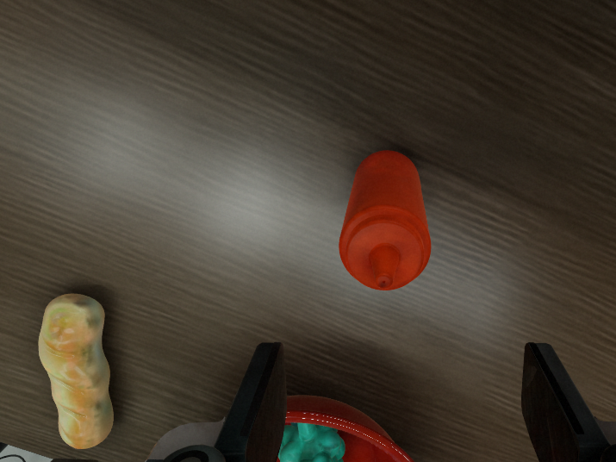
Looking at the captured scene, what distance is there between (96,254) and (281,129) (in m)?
0.129

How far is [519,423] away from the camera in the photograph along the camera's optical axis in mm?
294

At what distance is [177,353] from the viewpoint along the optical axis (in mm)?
308

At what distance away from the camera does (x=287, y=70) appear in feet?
0.793

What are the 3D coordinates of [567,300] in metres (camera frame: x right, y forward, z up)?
(0.154, 0.261, -0.041)

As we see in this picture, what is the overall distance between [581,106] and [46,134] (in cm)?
27.7

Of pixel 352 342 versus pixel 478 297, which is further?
pixel 352 342

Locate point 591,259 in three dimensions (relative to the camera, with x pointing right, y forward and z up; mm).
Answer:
(163, 250, -17)

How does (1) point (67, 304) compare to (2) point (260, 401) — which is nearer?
(2) point (260, 401)

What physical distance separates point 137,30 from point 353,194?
0.136 metres

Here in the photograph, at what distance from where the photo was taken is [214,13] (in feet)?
0.781

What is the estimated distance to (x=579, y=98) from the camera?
22.4 cm

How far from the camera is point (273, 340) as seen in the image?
296mm

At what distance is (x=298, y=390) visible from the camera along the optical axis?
12.05 inches

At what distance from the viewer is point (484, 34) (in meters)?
0.221

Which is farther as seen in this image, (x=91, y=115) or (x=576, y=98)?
(x=91, y=115)

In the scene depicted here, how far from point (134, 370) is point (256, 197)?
0.140m
